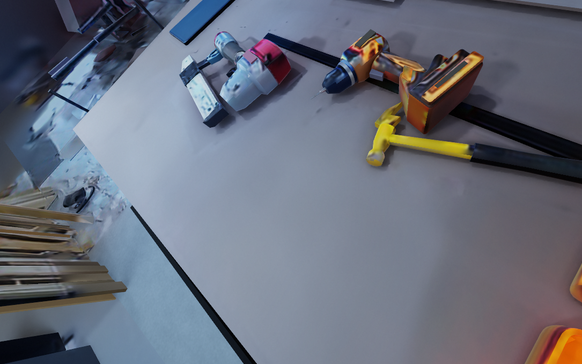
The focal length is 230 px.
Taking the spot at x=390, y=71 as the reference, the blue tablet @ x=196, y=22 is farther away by 46.4cm.
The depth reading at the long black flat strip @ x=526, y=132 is 30.3cm.
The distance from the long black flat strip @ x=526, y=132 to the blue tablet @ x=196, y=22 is 103.3cm.
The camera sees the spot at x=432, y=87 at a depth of 30.5cm.
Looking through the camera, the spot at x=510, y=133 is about 31.1cm away.
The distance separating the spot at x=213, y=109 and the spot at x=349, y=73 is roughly 33.1cm.
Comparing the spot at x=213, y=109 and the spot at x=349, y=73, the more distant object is the spot at x=213, y=109.
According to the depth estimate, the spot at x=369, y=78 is 45.5cm from the camera.
